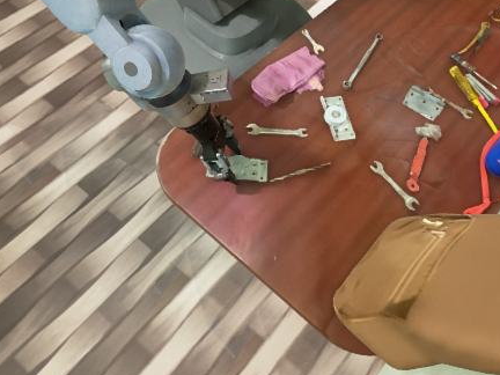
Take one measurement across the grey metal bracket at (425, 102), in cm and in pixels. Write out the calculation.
True size ≈ 8.5 cm
Edges: (408, 92), (440, 111)
Size in pixels = √((440 − 408)² + (111 − 92)²) = 37 px
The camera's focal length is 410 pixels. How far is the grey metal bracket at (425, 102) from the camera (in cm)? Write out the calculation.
Distance from the camera = focal length × true size ÷ size in pixels = 410 × 8.5 ÷ 37 = 94.2 cm
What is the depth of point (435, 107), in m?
0.948
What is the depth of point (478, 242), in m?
0.600
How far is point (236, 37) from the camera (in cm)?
116.2
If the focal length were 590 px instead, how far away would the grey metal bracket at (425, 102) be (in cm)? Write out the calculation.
Distance from the camera = focal length × true size ÷ size in pixels = 590 × 8.5 ÷ 37 = 135.5 cm
